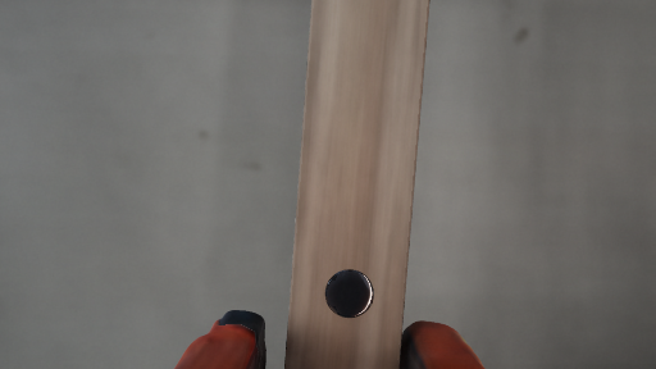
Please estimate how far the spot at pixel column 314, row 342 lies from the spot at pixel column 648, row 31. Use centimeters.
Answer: 11.4 cm
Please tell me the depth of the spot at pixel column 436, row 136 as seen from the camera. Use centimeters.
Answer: 17.3 cm
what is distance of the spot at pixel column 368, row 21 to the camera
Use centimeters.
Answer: 11.1 cm
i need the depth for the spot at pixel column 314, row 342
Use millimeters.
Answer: 114 mm
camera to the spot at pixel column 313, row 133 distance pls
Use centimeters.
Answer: 11.2 cm
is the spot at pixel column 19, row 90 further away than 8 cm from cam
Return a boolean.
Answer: true
